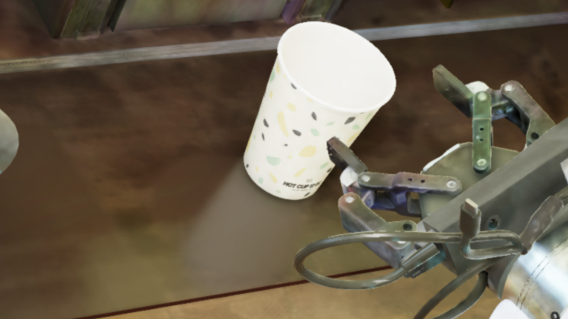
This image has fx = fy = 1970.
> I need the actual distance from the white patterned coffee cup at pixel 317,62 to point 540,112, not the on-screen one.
roughly 0.20 metres
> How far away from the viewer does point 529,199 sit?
roughly 1.17 metres
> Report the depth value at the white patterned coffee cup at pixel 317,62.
roughly 1.43 metres
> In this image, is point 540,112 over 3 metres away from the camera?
no
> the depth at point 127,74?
roughly 1.47 metres
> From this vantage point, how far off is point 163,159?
roughly 1.42 metres
